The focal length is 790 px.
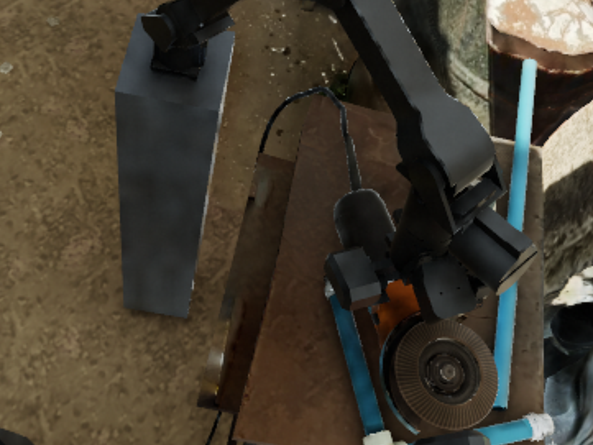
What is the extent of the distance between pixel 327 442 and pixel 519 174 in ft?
1.442

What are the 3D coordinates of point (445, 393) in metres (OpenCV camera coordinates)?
(0.155, 0.175, 0.833)

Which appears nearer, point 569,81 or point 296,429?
point 296,429

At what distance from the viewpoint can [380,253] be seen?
2.959 feet

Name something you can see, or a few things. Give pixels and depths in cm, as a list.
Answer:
- long blue pipe (523,120): 110.1 cm

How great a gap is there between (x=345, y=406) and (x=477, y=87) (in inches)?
30.25

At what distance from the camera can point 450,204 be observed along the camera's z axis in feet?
2.373

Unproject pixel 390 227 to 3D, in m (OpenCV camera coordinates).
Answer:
(0.109, 0.005, 0.920)

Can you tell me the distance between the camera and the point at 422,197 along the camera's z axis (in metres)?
0.715

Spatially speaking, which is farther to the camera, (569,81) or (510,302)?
(569,81)

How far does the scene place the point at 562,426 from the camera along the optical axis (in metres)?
1.311

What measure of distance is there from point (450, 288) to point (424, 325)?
0.247ft

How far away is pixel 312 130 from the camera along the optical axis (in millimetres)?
1057

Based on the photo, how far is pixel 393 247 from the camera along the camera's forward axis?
0.822m

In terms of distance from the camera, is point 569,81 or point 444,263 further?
point 569,81

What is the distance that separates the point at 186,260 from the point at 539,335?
28.41 inches

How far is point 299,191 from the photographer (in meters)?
1.012

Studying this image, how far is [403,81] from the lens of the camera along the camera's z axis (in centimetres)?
68.0
